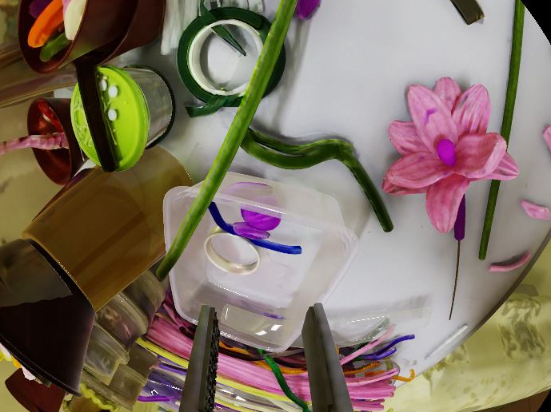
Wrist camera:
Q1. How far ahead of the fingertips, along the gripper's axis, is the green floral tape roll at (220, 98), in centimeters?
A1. 8.5

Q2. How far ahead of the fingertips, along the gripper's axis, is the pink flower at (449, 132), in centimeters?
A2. 3.9

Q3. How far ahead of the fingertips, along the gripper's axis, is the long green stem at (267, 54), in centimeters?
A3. 5.2

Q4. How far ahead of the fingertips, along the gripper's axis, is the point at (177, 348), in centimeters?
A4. 4.8

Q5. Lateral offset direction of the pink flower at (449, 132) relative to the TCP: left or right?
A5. right

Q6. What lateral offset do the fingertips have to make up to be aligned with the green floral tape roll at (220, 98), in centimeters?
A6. 2.4 to the left

